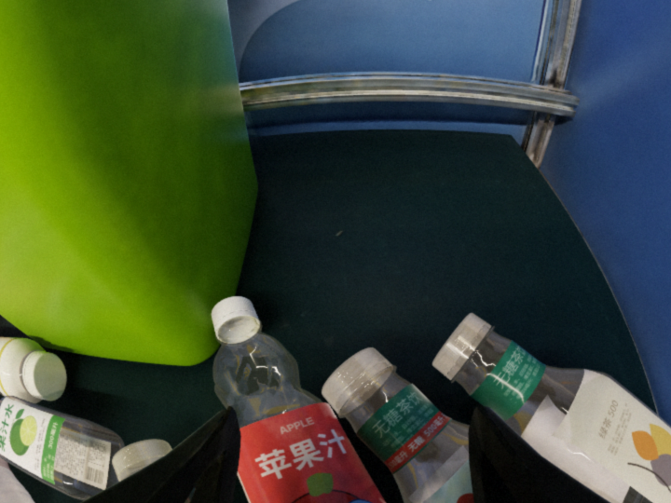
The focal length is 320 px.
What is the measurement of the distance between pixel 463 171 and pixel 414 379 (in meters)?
0.251

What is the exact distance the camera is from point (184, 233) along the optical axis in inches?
6.54

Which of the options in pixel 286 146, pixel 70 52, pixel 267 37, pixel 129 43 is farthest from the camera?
pixel 286 146

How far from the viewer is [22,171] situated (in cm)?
7.3

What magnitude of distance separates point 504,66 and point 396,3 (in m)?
0.166

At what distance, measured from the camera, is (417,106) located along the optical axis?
15.95 inches

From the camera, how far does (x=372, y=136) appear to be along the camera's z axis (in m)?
0.409

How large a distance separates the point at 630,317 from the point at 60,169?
1.528 ft

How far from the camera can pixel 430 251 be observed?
0.268m

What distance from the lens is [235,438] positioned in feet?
0.297

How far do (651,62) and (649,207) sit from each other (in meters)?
0.152

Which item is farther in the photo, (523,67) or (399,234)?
(523,67)

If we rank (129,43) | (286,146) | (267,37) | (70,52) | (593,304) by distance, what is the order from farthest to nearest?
(286,146) → (267,37) → (593,304) → (129,43) → (70,52)

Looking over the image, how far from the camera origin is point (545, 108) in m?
0.323

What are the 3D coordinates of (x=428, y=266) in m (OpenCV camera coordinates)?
(0.077, 0.013, 0.258)

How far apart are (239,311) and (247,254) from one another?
99mm

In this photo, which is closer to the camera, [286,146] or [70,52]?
[70,52]

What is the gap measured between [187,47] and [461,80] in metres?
0.298

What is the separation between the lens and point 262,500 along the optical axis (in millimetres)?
104

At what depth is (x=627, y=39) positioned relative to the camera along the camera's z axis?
0.186 m

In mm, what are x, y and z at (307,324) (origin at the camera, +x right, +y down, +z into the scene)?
(-21, 54, 231)

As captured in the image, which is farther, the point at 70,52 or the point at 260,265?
the point at 260,265

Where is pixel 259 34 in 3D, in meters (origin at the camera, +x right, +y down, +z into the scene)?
(-0.095, -0.266, 0.326)
